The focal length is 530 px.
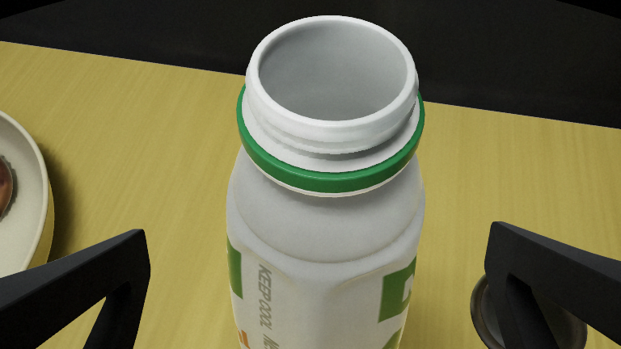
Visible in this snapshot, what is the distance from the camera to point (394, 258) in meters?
0.128

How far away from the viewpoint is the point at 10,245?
0.301 metres

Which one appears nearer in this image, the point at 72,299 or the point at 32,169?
the point at 72,299

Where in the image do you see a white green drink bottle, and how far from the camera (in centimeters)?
(293, 270), 12.5 centimeters

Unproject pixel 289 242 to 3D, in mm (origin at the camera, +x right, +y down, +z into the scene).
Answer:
(-5, 15, 121)

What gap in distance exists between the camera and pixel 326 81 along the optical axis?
131 millimetres

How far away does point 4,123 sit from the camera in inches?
12.82

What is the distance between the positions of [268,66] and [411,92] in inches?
1.26

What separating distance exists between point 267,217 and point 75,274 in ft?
0.136

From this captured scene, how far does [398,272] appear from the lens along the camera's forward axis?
5.35 inches

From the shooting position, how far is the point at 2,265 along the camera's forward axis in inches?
11.56

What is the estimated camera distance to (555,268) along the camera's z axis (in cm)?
10.0

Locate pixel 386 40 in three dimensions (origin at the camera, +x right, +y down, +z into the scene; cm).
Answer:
(1.6, -2.9, 11.3)

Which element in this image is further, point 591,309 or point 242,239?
point 242,239

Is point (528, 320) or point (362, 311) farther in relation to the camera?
point (362, 311)

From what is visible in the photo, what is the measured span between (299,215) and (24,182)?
0.271m

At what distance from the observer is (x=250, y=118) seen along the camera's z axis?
0.111 m

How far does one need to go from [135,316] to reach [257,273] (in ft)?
0.103
